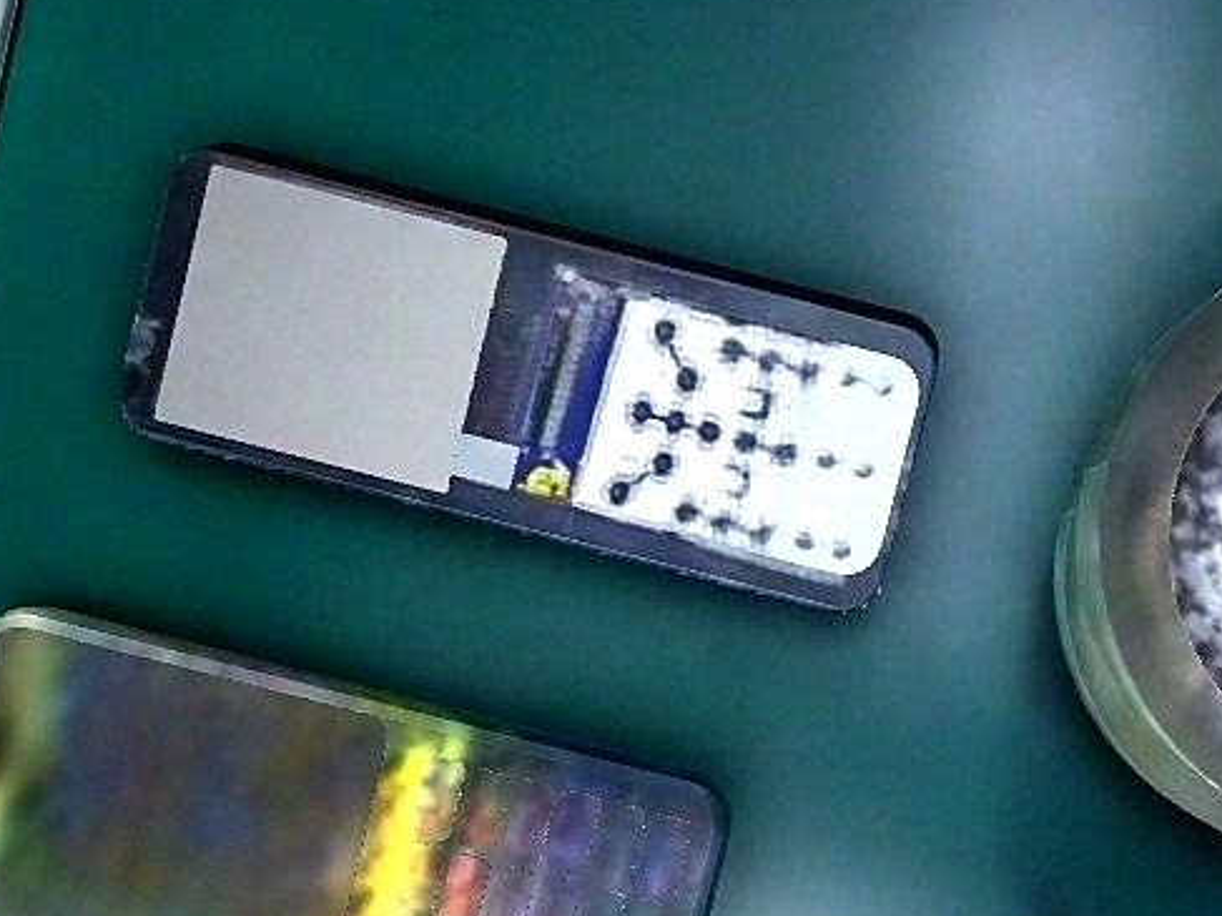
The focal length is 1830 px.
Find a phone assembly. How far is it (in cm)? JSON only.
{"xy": [520, 412], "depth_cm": 30.0}
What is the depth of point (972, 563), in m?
0.31
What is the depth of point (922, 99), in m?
0.30
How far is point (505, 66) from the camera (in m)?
0.31
